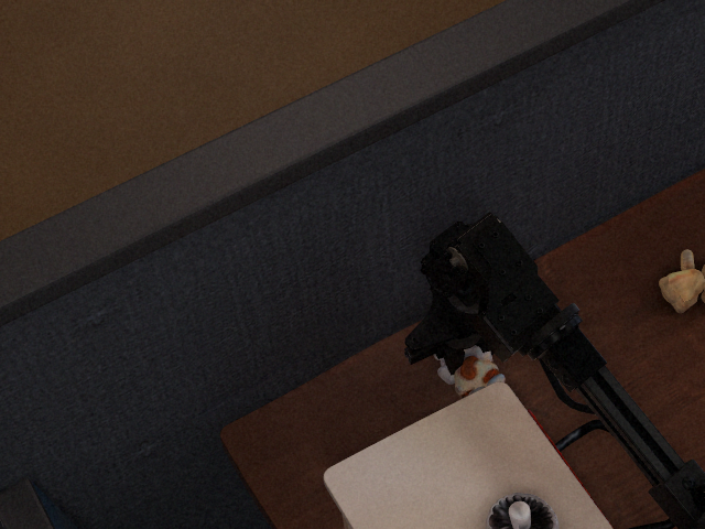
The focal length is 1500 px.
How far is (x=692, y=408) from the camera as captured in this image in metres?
1.165

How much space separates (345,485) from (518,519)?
130mm

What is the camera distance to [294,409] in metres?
1.189

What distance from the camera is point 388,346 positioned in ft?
3.995

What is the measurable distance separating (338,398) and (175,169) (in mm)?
276

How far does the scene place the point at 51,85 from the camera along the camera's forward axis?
1511 millimetres

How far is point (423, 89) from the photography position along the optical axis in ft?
3.376

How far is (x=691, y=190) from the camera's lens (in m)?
1.289

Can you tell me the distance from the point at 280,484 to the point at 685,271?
1.212ft

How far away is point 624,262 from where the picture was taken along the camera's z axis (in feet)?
4.100

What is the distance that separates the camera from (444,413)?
1.061 m

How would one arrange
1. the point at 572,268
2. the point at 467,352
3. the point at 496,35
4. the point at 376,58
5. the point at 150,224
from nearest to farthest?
the point at 150,224 → the point at 496,35 → the point at 467,352 → the point at 572,268 → the point at 376,58

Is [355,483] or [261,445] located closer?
[355,483]

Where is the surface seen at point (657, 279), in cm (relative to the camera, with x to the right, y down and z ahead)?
(25.1, 1.2, 123.8)

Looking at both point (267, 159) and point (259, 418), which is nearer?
point (267, 159)

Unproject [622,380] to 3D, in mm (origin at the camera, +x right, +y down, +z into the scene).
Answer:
(213, 92, 1184)

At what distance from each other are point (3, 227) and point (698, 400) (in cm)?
65.9
